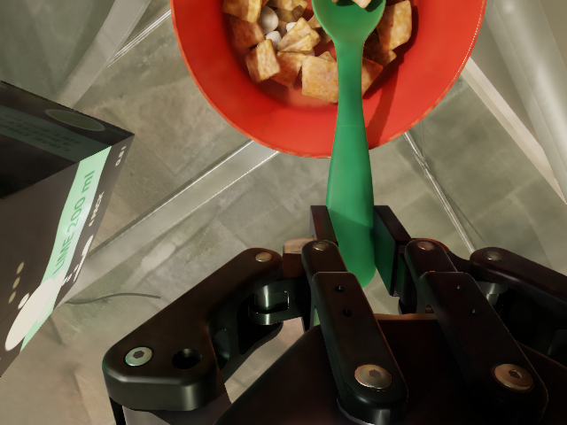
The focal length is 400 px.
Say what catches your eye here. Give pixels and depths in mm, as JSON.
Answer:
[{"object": "cereal square", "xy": [299, 48], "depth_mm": 187}, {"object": "white oval food", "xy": [272, 19], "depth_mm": 181}]

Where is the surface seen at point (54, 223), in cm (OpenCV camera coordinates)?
(-9.5, 0.5, 16.5)

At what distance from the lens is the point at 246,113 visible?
0.591ft

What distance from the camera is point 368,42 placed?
18.9 centimetres

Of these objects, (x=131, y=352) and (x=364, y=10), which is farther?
(x=364, y=10)

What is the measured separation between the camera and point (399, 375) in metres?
0.072

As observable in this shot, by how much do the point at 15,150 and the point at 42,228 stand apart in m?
0.031

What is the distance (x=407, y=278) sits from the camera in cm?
12.9

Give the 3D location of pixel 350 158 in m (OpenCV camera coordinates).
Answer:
(0.028, -0.022, 0.163)

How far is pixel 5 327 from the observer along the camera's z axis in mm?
164

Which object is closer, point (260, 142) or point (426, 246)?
point (426, 246)

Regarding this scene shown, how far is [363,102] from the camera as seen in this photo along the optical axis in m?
0.200

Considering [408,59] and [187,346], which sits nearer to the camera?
[187,346]

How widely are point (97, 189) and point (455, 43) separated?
17.9 cm

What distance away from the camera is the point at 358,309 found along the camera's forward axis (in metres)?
0.090

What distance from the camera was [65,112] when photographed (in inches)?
8.04

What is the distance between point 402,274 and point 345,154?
5.6 centimetres
